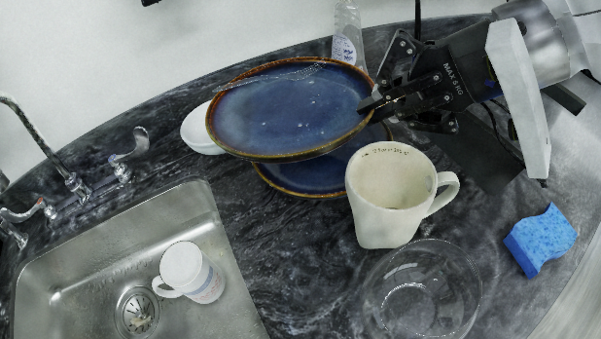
estimated width of the cream mug at (385, 206) (centimetres): 10.4
the white mug at (191, 264)-the blue sponge at (553, 237) closer to camera: blue sponge
viewer distance to the sink drain strainer at (144, 318) (centimetres): 42.3
the cream mug at (385, 206) depth from viewpoint (centimetres): 35.6
